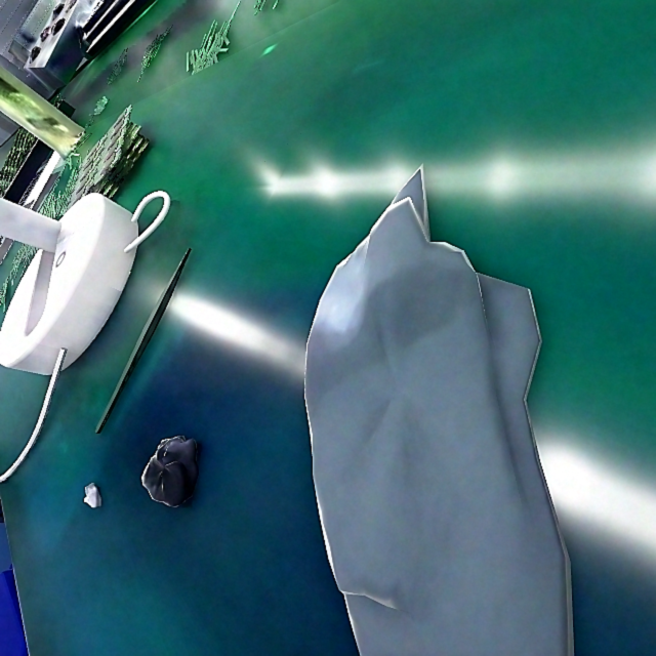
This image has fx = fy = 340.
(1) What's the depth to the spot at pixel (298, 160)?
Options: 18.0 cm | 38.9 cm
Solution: 18.0 cm
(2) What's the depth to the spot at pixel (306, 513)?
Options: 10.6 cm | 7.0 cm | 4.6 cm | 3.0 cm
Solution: 10.6 cm
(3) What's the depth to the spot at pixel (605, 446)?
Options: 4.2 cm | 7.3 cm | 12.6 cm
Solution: 7.3 cm
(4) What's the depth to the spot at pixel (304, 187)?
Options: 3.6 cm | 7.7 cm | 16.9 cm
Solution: 16.9 cm
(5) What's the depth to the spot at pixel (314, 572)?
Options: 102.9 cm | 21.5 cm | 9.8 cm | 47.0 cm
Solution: 9.8 cm
